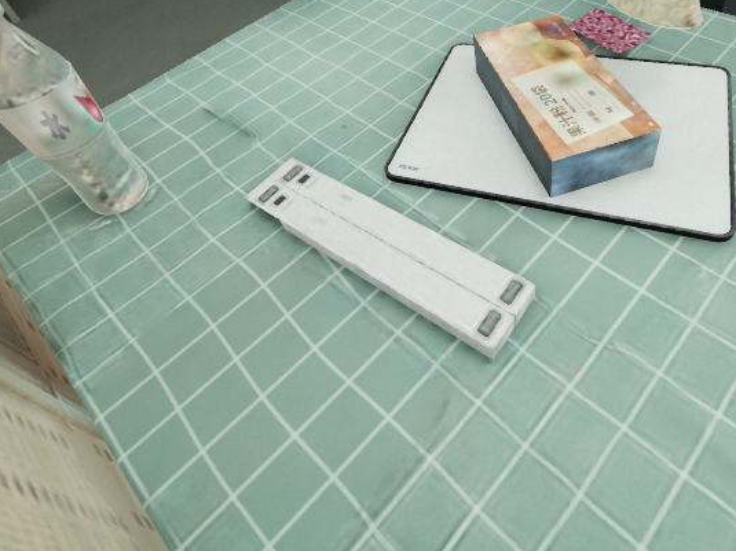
Of the long white box @ (391, 261) and the whiteboard @ (442, 125), the more remote from the camera is the whiteboard.
Between the spot at (120, 133) and the spot at (183, 379), the one lying at greater depth is the spot at (120, 133).
The clear plastic bottle @ (25, 85) is at a depth of 16.3in.
Of the spot at (427, 335) and the spot at (695, 401), the one sitting further away is the spot at (427, 335).
